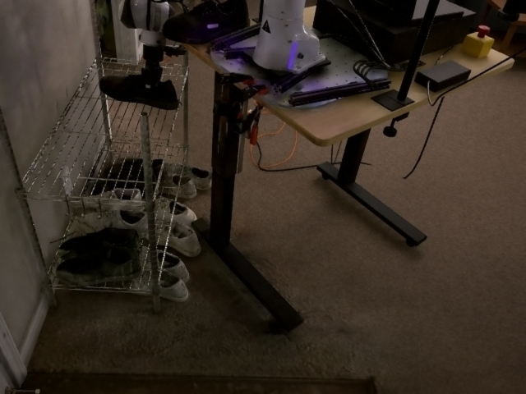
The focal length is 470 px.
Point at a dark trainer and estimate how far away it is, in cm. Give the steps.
Position in the image: (117, 268)
Endpoints: (94, 252), (98, 283)
Apparent size = √((98 − 94)² + (283 − 252)²) = 31 px
True size ≈ 11.2 cm
Distance = focal length × true size ÷ apparent size = 470 × 11.2 ÷ 31 = 169.8 cm
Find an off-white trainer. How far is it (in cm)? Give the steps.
Position in the image: (186, 244)
Endpoints: (179, 251), (190, 227)
Apparent size = √((190 − 179)² + (251 − 227)²) = 26 px
True size ≈ 11.2 cm
Distance = focal length × true size ÷ apparent size = 470 × 11.2 ÷ 26 = 202.5 cm
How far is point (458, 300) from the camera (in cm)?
199.6
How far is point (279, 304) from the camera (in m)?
1.80
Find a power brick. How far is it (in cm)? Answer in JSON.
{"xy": [444, 75], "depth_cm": 140.7}
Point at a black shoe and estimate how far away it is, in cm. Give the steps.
Position in the image: (136, 88)
Endpoints: (99, 82), (176, 96)
Apparent size = √((176 − 99)² + (96 − 82)²) = 78 px
True size ≈ 30.7 cm
Distance = focal length × true size ÷ apparent size = 470 × 30.7 ÷ 78 = 185.0 cm
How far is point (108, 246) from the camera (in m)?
1.69
